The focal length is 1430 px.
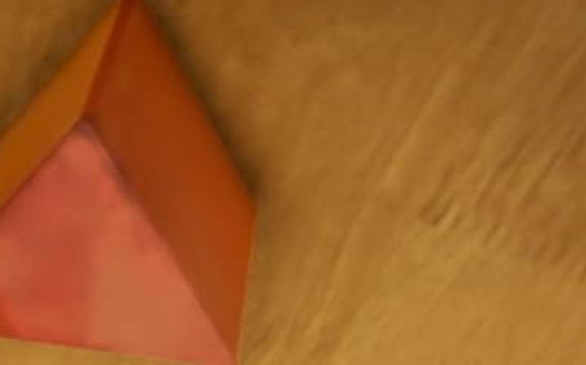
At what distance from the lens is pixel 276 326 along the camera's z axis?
0.26 m

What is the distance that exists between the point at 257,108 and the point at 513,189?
46mm

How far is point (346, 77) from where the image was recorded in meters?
0.23

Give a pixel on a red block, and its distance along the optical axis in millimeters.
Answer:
(137,184), 196 millimeters

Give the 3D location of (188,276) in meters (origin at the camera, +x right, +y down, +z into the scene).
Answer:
(-0.015, 0.013, 0.204)

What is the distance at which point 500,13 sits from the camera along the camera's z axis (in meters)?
0.22

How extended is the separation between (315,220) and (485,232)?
0.03 metres

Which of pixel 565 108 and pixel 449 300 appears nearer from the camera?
pixel 565 108

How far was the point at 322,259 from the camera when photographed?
251mm

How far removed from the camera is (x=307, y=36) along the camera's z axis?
0.738ft

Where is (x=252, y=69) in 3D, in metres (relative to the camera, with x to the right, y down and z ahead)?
(-0.007, -0.018, 0.229)

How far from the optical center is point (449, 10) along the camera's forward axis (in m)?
0.22

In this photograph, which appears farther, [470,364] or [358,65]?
[470,364]

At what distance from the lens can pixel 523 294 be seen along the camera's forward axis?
254 millimetres

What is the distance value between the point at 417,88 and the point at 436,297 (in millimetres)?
44

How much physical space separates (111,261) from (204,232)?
1.9cm

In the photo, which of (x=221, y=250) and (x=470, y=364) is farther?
(x=470, y=364)

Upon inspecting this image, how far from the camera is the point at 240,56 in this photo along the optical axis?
0.747ft
